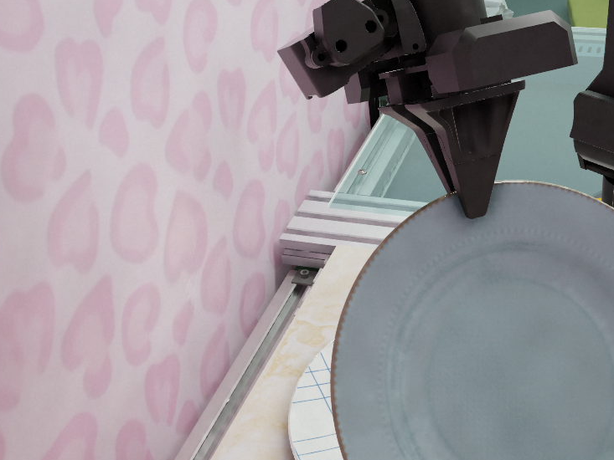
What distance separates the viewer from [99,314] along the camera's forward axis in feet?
2.29

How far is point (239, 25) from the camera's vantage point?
33.50 inches

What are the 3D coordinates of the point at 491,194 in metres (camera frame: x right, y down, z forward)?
(0.102, -0.020, 0.563)

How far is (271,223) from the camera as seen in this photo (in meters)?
0.96

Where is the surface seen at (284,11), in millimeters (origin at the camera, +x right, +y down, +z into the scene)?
(-21, -201, 931)

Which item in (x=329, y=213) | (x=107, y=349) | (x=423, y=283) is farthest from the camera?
(x=329, y=213)

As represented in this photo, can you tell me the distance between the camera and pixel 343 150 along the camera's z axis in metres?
1.12

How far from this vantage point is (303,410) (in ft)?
2.46

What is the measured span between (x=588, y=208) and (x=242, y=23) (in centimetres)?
38.8

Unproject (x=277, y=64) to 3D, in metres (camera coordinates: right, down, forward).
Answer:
(-0.027, -0.151, 0.931)

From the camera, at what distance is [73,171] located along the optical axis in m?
0.65

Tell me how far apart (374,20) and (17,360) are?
11.81 inches

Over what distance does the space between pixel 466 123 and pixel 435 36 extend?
5.1cm

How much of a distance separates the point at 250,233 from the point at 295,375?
0.538 ft

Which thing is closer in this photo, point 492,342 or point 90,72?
point 492,342

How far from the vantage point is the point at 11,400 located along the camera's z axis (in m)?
0.62

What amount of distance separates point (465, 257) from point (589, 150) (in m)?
0.29

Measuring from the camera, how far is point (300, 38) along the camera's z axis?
524mm

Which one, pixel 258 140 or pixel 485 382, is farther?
pixel 258 140

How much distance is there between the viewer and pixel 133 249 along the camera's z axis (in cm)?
73.1

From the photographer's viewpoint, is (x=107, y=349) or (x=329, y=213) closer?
(x=107, y=349)

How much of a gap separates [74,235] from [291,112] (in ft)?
1.17

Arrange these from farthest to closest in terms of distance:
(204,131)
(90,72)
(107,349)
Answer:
1. (204,131)
2. (107,349)
3. (90,72)
